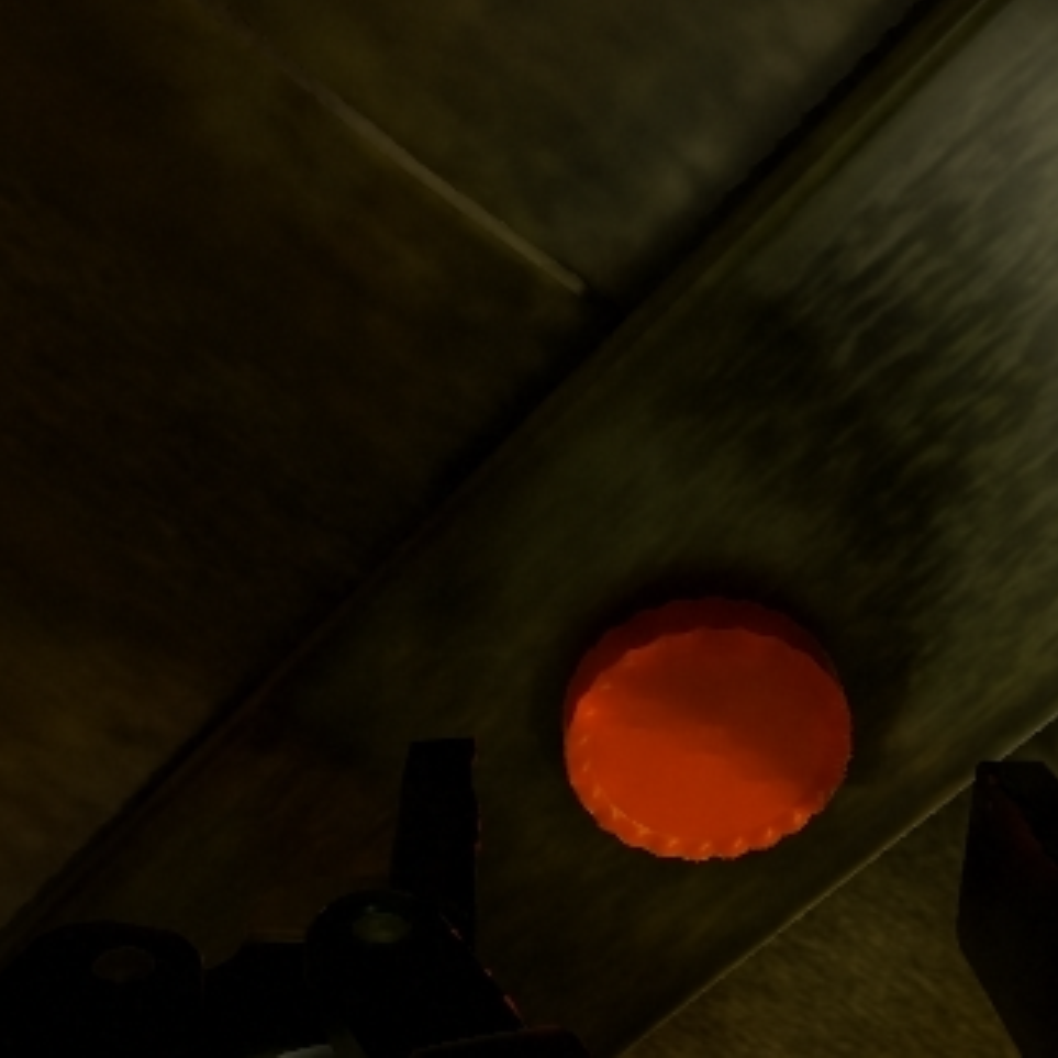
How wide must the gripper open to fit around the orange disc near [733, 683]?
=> The orange disc near [733, 683]: about 3.2 cm.
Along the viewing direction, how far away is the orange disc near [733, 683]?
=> 17.2 cm from the camera.
